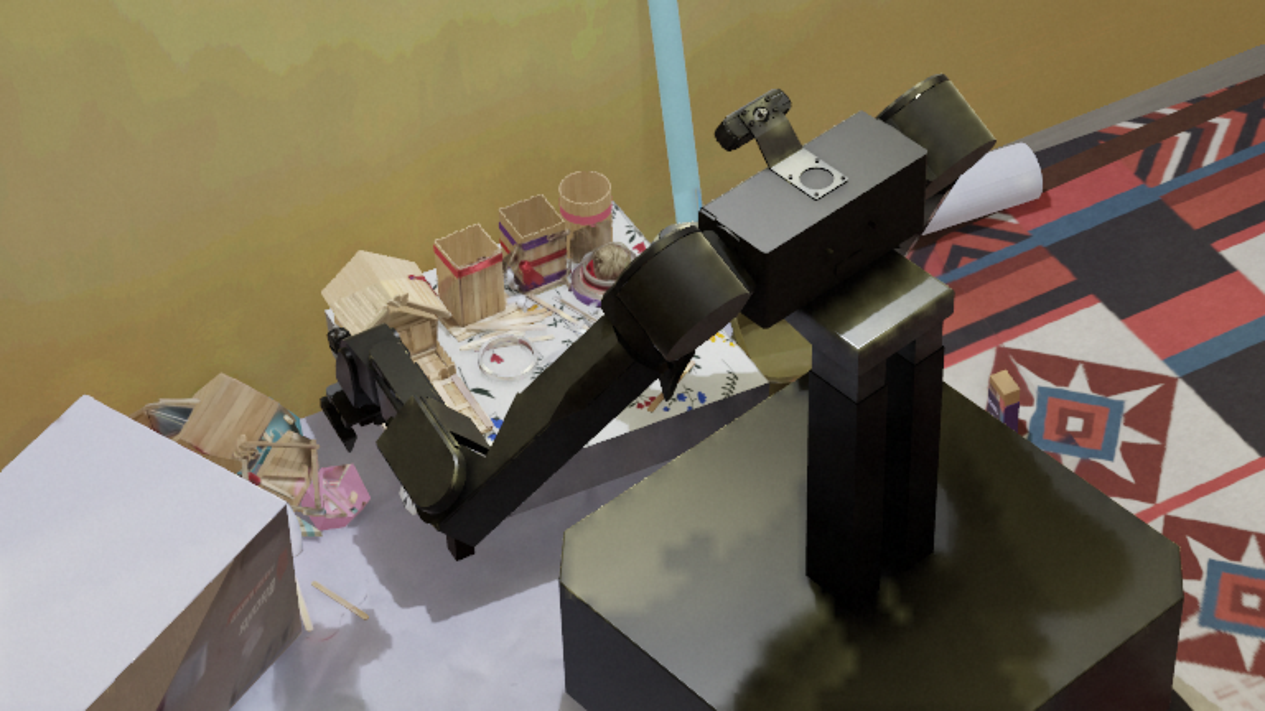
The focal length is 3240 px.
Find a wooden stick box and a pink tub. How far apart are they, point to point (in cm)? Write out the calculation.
Wooden stick box: pixel (455, 255), depth ≈ 443.0 cm
Pink tub: pixel (333, 481), depth ≈ 443.5 cm
Gap in the image plane ≈ 35.1 cm
Depth gap = 443.5 − 443.0 = 0.5 cm
Distance = √(gap in the image plane² + depth gap²) = √(35.1² + 0.5²) = 35.1 cm
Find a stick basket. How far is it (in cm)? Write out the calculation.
Pixel: (539, 236)
Edge pixels: (530, 198), (540, 292)
Span in the image = √((540 − 530)² + (292 − 198)²) = 95 px
Physical span ≈ 13.1 cm
Distance from the camera = focal length × physical span ÷ span in the image = 3240 × 13.1 ÷ 95 = 446.8 cm
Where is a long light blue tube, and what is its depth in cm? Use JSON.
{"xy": [681, 180], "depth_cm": 447.9}
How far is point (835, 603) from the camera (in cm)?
397.8
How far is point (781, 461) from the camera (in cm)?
415.9
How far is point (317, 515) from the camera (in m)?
4.40
